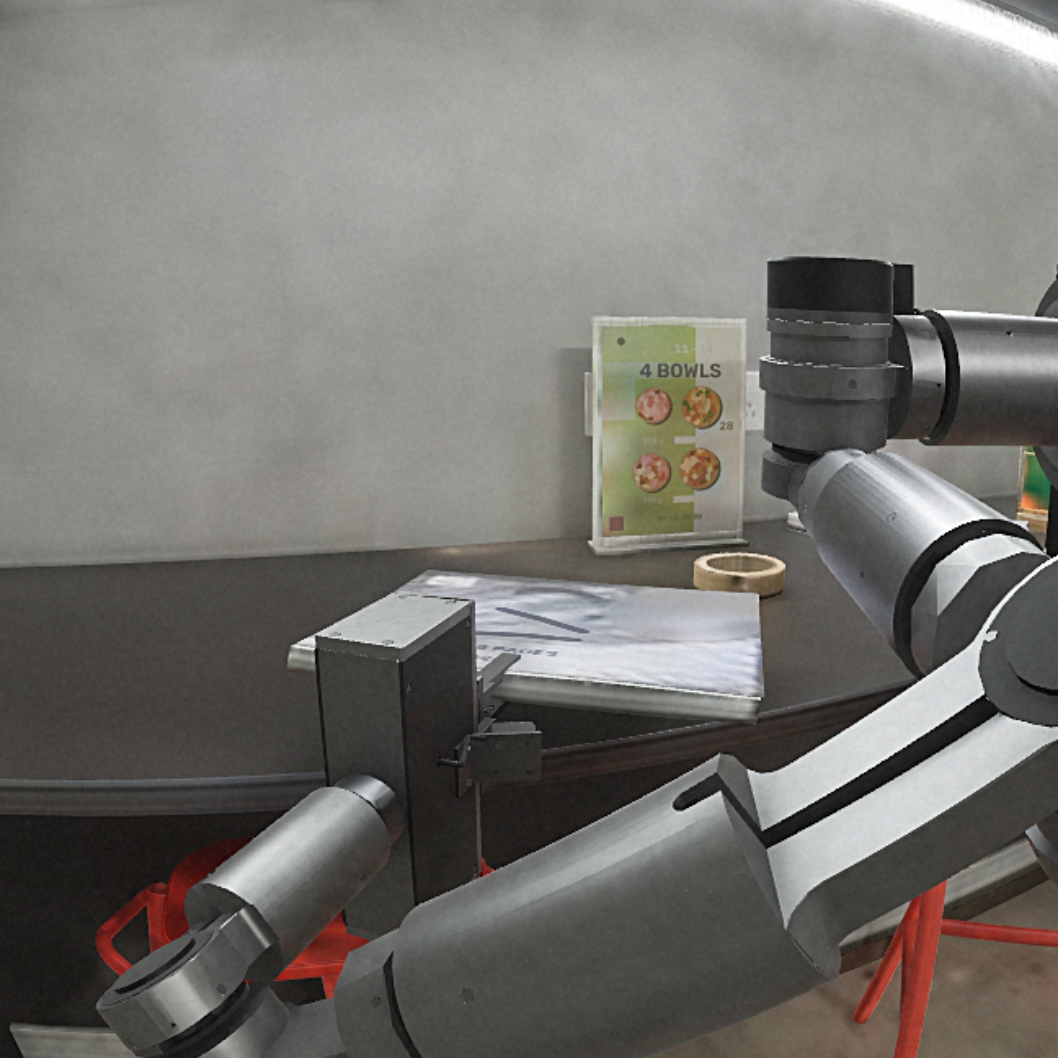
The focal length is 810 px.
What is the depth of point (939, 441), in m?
0.424
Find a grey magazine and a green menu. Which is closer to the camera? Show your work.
Grey magazine: at (621, 647), depth ≈ 52.6 cm
Green menu: at (657, 467), depth ≈ 105.6 cm
Comparison: 52.6 < 105.6
Closer to the camera: grey magazine
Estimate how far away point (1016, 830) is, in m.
0.127
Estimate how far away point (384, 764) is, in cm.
32.5
